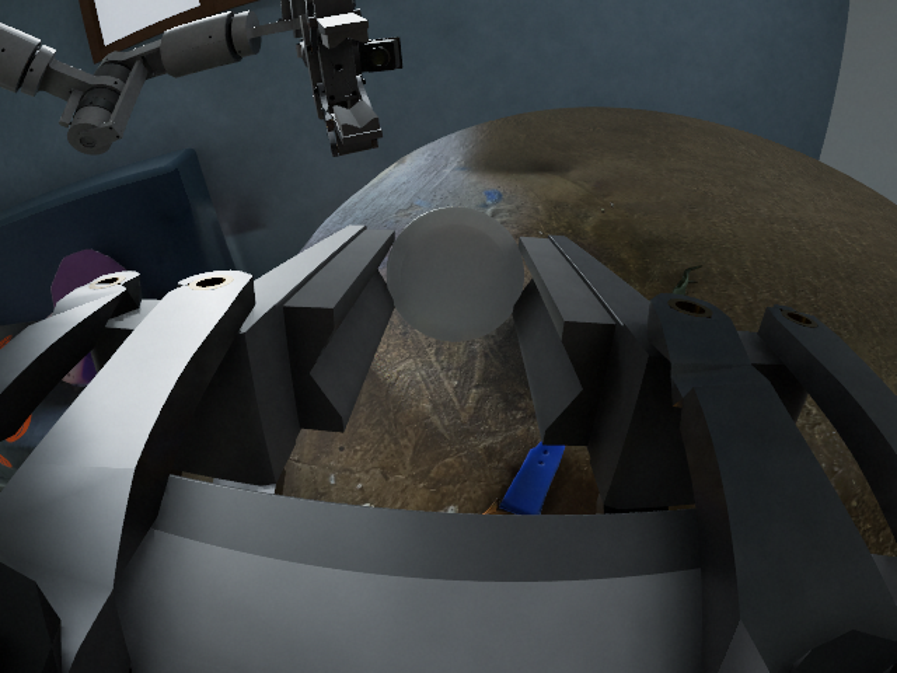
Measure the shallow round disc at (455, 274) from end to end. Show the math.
Actual size ~ 3.5 cm
Opposite edges: (386, 274), (523, 274)
Size in the image = 523 - 386 = 137 px
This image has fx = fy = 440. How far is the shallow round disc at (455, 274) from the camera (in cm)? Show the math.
Distance = focal length * actual size / size in the image = 440 * 3.5 / 137 = 11.2 cm
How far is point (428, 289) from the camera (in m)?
0.112
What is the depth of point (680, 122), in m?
0.693
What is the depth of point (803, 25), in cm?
82.3
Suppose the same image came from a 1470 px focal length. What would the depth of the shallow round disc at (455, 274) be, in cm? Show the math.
Distance = focal length * actual size / size in the image = 1470 * 3.5 / 137 = 37.6 cm
